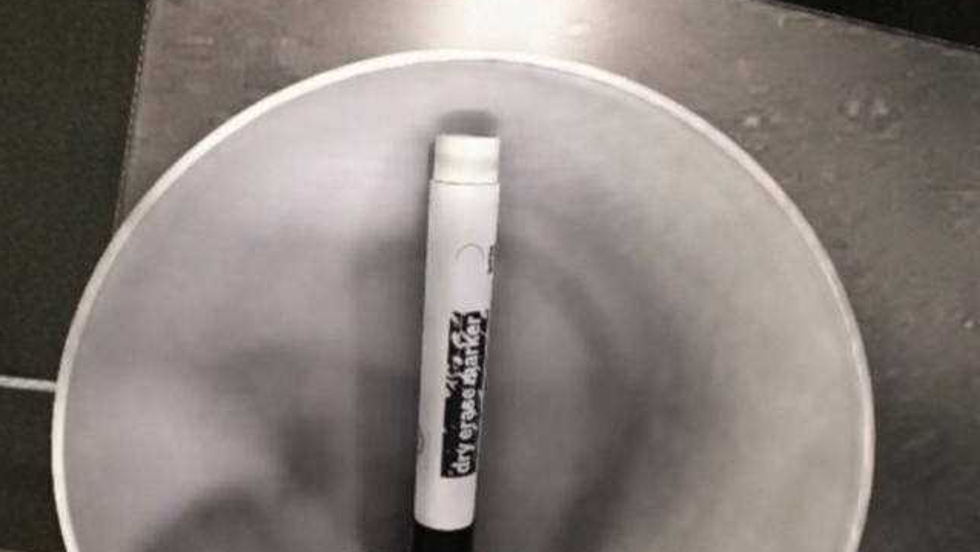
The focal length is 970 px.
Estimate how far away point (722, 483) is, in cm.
24.6
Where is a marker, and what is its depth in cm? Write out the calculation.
Position in the image: (449, 478)
Opposite edges: (437, 528), (469, 133)
Apparent span = √((469 − 437)² + (528 − 133)²) = 396 px
Physical span ≈ 9.6 cm
Depth = focal length × physical span / apparent span = 970 × 9.6 / 396 = 23.5 cm
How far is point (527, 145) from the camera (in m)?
0.229
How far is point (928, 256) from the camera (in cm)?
25.7
